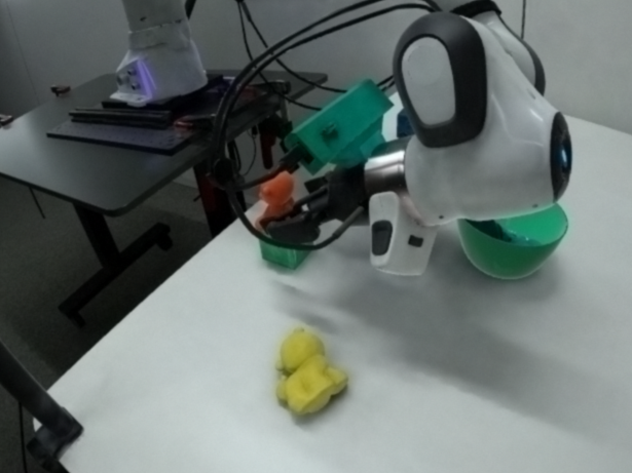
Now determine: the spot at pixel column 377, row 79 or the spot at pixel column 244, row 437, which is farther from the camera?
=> The spot at pixel column 377, row 79.
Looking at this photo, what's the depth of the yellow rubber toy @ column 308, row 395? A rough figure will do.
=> 38 centimeters.
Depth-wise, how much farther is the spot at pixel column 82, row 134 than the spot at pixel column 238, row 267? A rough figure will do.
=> 18 centimeters.
